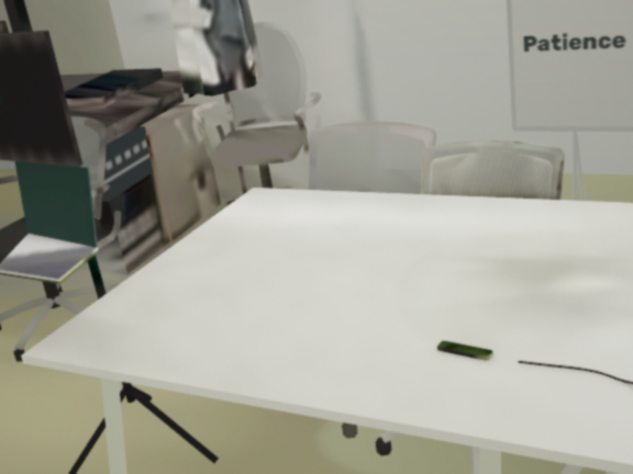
I'd like the distance from the camera to the spot at pixel (273, 370). ~6.7 ft.
What's the range from the camera to the dark rectangular bar at (474, 353)? ~6.5 ft.
How far does the spot at pixel (546, 331) lie from the point of view of this shot? ~6.7 ft.
How far away from the viewer does the spot at pixel (137, 318) sit? ~7.8 ft.
How far from the spot at pixel (273, 370) is the dark rectangular bar at (474, 353)? ~1.5 ft.
Straight-line distance, the spot at pixel (557, 425) to the spot at pixel (137, 318)? ~3.8 ft.
distance from camera to the spot at pixel (320, 396)? ~6.3 ft.
